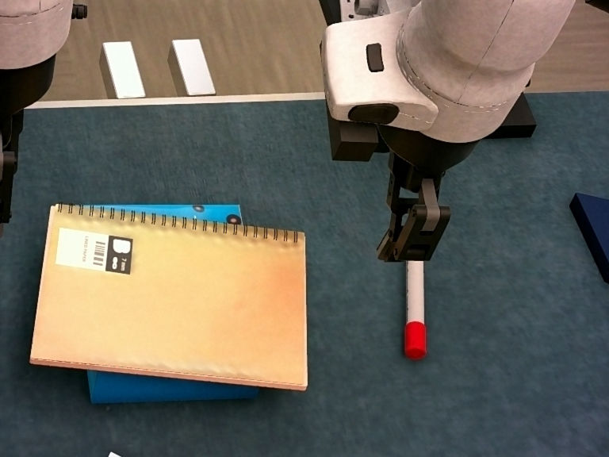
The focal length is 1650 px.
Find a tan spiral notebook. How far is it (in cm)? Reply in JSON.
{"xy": [126, 318], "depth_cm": 128.8}
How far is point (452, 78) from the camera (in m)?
1.02
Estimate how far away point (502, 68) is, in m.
1.00
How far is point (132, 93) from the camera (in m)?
1.58
